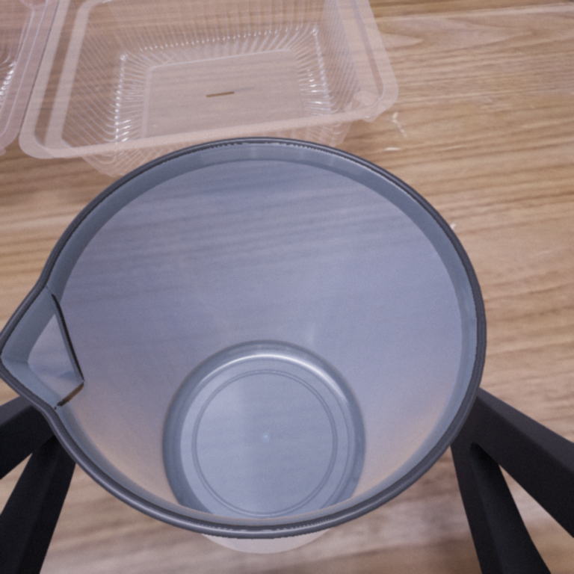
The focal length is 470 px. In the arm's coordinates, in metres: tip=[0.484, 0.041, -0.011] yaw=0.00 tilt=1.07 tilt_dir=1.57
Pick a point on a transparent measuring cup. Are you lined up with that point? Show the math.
Transparent measuring cup: pixel (282, 314)
Where the gripper would land if it went straight down: (268, 442)
Offset right in the picture ≈ 0.004 m
Offset up in the picture ≈ 0.034 m
Picture right, in the arm's axes = (cos(yaw), sin(yaw)) = (cos(0.00), sin(0.00)) = (1.000, 0.000)
Picture up, in the arm's axes = (-sin(yaw), cos(yaw)) = (0.000, 1.000)
Move = offset right × picture right + offset up × picture up = 0.004 × (1.000, 0.000) + 0.034 × (0.000, 1.000) = (0.004, 0.034) m
New position = tip + move = (0.484, 0.041) + (0.004, 0.034) = (0.488, 0.075) m
Distance to move = √(0.004² + 0.034²) = 0.034 m
Lined up (within 0.02 m)? 0.034 ≥ 0.02, so no
